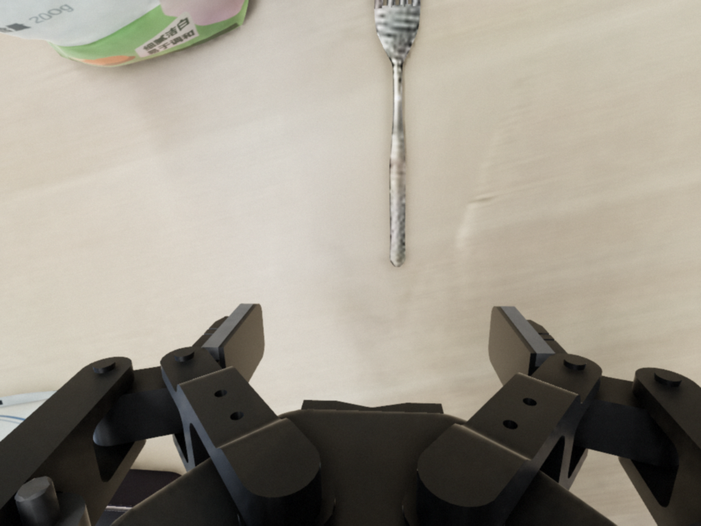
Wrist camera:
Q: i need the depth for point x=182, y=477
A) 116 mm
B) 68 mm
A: B) 68 mm
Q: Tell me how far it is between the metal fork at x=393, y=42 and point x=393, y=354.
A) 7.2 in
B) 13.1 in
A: A) 7.2 in
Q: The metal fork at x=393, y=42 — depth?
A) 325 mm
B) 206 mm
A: B) 206 mm
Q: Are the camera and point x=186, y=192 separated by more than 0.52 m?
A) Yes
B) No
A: B) No
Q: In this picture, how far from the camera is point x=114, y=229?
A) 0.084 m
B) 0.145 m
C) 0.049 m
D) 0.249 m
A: D) 0.249 m
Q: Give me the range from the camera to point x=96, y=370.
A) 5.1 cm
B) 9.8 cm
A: B) 9.8 cm
